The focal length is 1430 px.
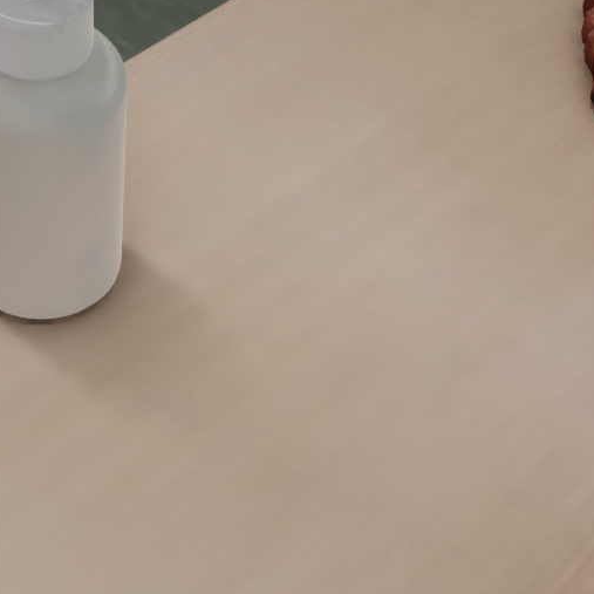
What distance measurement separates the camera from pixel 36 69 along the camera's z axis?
382mm

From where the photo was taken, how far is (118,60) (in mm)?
406

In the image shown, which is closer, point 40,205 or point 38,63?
point 38,63

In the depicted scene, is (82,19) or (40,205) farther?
(40,205)

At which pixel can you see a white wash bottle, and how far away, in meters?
(72, 137), 0.391 meters

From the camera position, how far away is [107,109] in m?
0.395

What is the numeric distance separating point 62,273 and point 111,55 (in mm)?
68

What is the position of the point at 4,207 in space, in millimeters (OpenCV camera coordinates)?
(-84, -25, 408)

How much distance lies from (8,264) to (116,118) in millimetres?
58

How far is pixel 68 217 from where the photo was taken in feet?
1.355

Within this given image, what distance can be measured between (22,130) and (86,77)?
0.91 inches

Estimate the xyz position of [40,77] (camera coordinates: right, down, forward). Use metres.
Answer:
(-0.069, -0.059, 0.384)

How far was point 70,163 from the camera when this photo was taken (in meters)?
0.398

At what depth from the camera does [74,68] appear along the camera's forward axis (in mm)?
388

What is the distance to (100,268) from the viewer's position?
1.444 ft

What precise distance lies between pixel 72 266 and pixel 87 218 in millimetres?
19

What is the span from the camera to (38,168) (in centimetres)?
39.5
